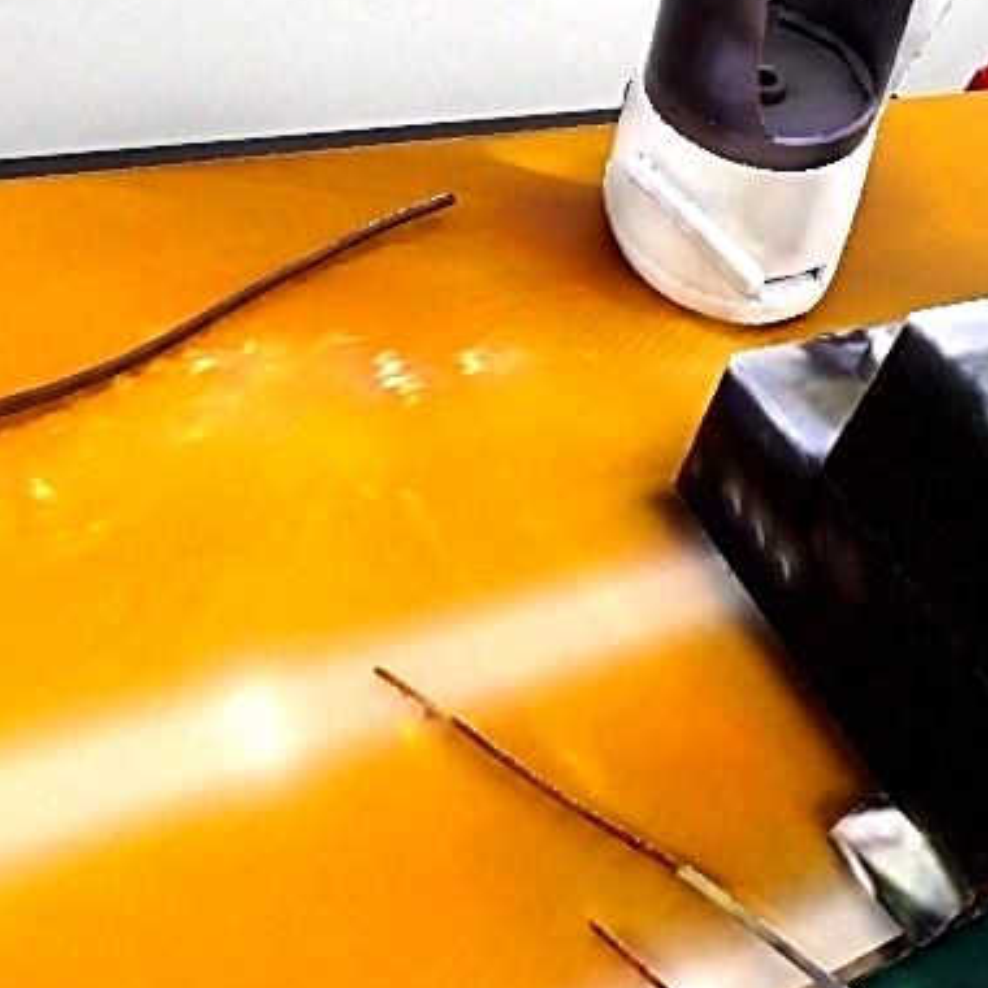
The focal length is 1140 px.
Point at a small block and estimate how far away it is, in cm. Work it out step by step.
Pixel: (924, 872)
Opposite edges: (871, 893), (928, 842)
Size in pixels = √((928 - 871)² + (893 - 842)²) = 76 px
True size ≈ 2.5 cm
Distance = focal length · true size / size in pixels = 1140 · 2.5 / 76 = 37.5 cm
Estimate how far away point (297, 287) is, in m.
0.482
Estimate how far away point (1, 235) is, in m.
0.462
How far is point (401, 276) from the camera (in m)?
0.501
